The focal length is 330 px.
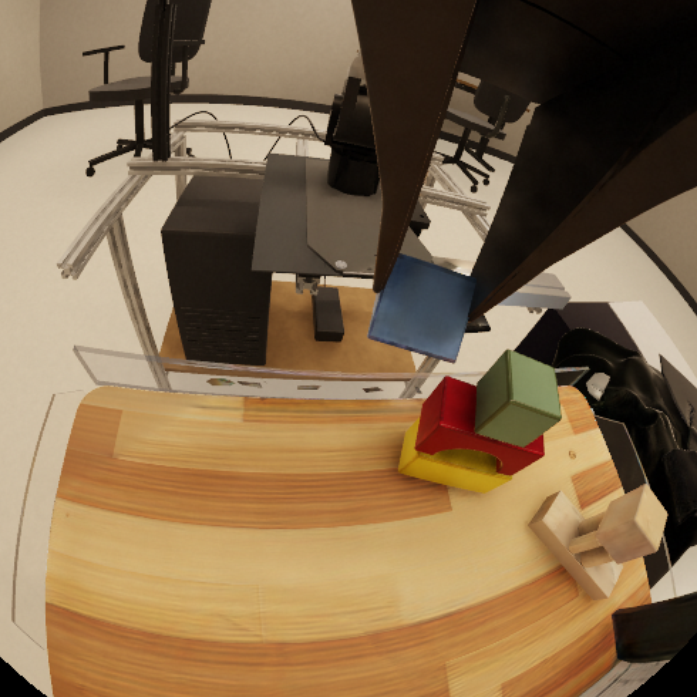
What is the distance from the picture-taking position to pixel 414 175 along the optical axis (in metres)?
0.06

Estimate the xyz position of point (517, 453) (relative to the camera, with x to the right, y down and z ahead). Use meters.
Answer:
(0.081, 0.052, 0.141)

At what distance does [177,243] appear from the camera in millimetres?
387

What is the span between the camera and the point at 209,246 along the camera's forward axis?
400 millimetres

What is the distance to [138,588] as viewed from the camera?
10.9 centimetres

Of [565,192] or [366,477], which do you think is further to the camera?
[366,477]

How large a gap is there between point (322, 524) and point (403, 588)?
56 millimetres

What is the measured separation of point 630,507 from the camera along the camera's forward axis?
0.12 m

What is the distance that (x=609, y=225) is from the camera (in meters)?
0.05

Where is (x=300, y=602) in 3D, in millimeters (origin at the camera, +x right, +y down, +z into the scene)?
(-21, 124, 128)

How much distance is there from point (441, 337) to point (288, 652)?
0.16 metres

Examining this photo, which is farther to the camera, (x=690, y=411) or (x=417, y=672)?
(x=690, y=411)

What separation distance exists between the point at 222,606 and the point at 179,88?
1.79 metres

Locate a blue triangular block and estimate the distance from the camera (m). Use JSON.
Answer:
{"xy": [434, 309], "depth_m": 0.099}

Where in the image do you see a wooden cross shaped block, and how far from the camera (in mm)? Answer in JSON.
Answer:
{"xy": [591, 544], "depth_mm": 135}

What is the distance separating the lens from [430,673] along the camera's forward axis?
0.11 meters

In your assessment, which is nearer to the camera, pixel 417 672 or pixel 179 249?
pixel 417 672

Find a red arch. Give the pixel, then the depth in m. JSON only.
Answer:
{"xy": [441, 411], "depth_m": 0.144}

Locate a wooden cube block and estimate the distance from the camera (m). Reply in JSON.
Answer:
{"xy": [642, 511], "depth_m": 0.113}

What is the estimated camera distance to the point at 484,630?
0.420ft

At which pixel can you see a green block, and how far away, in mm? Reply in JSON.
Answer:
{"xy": [519, 396], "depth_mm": 120}

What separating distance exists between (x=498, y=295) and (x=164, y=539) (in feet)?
0.58
